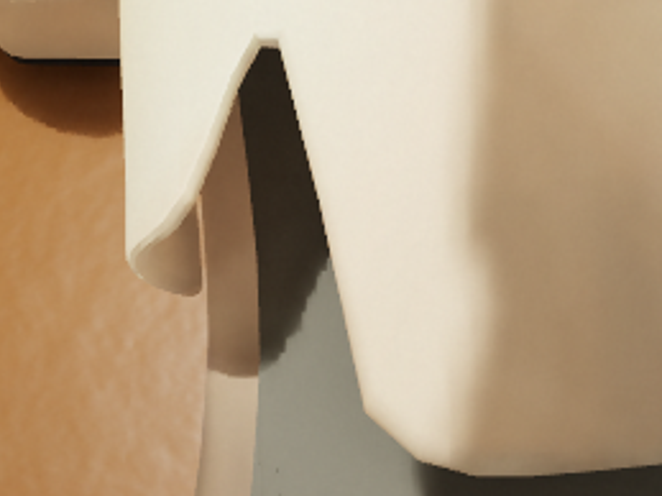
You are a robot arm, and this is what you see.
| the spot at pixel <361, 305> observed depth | 78 millimeters. |
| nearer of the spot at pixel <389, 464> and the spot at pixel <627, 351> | The spot at pixel <627, 351>. |
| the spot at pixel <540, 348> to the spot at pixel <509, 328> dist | 2 millimeters. |
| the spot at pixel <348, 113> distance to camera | 87 millimeters. |
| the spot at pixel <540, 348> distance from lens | 74 millimeters. |
